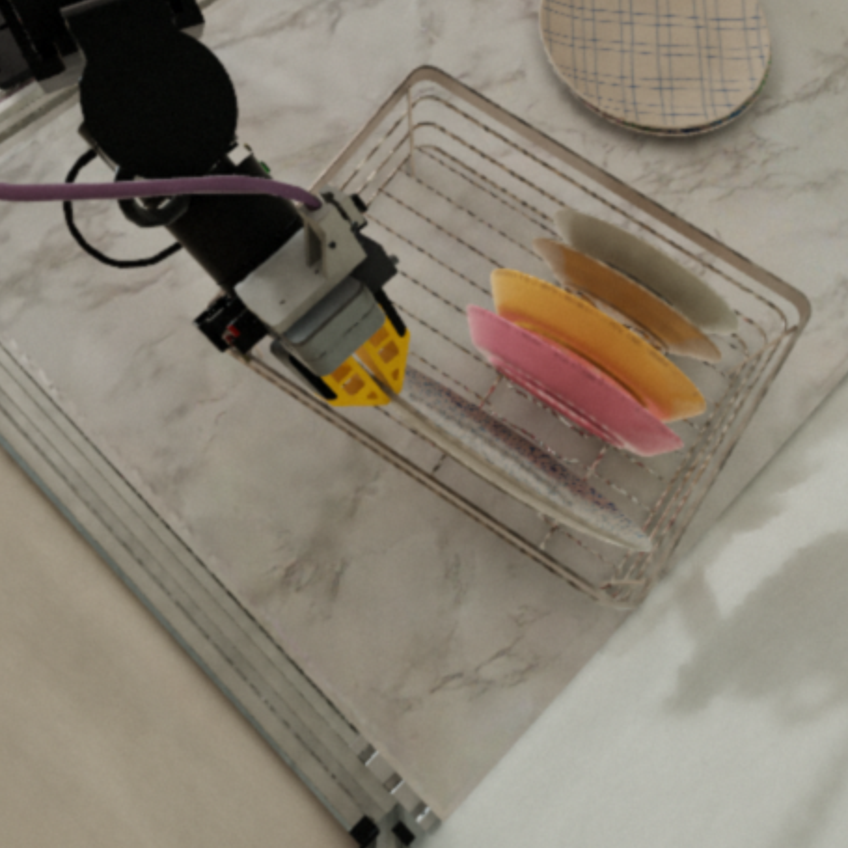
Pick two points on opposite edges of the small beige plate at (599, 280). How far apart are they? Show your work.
True size ≈ 17.7 cm
Opposite edges: (531, 241), (717, 361)
Size in the image = √((717 - 531)² + (361 - 241)²) = 221 px
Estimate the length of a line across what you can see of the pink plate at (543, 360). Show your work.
True size ≈ 17.6 cm
Opposite edges: (467, 320), (666, 452)
Size in the image = √((666 - 467)² + (452 - 320)²) = 239 px
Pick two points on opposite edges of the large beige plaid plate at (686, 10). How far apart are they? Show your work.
True size ≈ 24.5 cm
Opposite edges: (539, 31), (769, 31)
Size in the image = 769 - 539 = 230 px
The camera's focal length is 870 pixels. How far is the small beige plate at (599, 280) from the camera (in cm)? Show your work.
Depth = focal length × true size / size in the image = 870 × 17.7 / 221 = 69.7 cm
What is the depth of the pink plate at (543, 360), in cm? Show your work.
Depth = focal length × true size / size in the image = 870 × 17.6 / 239 = 64.1 cm
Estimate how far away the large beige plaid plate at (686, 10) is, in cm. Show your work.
Depth = focal length × true size / size in the image = 870 × 24.5 / 230 = 92.7 cm
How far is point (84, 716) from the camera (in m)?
0.36
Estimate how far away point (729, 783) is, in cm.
28.0
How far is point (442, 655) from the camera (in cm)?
71.0
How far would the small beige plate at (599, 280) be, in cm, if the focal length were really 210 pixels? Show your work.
Depth = focal length × true size / size in the image = 210 × 17.7 / 221 = 16.8 cm
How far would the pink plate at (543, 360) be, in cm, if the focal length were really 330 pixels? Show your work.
Depth = focal length × true size / size in the image = 330 × 17.6 / 239 = 24.3 cm
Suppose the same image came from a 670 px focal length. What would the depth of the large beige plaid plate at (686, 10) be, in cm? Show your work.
Depth = focal length × true size / size in the image = 670 × 24.5 / 230 = 71.4 cm
